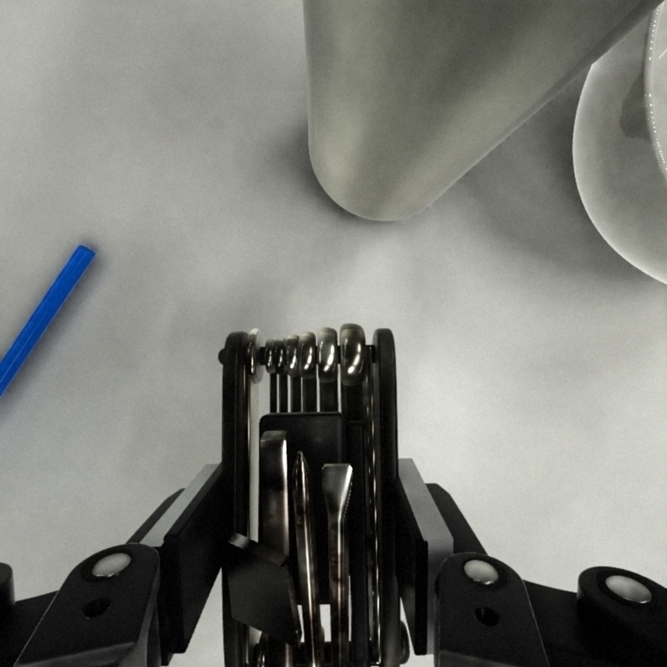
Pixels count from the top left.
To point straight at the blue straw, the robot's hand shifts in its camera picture up.
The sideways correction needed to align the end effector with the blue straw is 13 centimetres left.
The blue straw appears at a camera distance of 18 centimetres.
